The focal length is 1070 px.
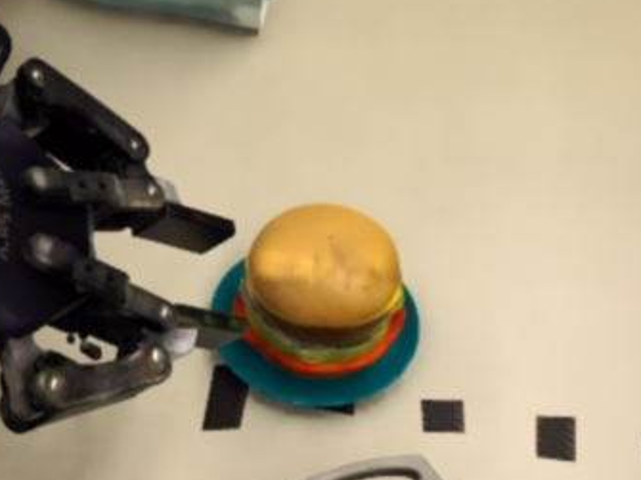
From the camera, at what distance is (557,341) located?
0.521 meters

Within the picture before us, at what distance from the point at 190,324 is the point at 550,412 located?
185 mm

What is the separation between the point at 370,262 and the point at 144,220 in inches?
4.00

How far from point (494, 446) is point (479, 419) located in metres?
0.015

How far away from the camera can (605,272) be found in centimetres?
55.5

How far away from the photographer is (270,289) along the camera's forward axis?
455 millimetres

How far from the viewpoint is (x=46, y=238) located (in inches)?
13.98

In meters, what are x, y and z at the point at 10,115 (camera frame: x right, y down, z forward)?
(-0.112, -0.045, 0.381)

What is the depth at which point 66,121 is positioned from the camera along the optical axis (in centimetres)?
39.8

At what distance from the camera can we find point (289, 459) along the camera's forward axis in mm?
462

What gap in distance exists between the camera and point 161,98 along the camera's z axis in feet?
2.017

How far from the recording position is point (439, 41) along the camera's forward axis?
67.4cm

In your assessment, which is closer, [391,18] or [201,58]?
[201,58]

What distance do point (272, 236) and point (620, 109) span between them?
27.5 cm

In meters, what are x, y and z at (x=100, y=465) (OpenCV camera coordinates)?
(-0.095, 0.097, 0.450)

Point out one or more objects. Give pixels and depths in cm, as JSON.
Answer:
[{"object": "toy hamburger", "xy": [310, 287], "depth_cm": 45.1}]
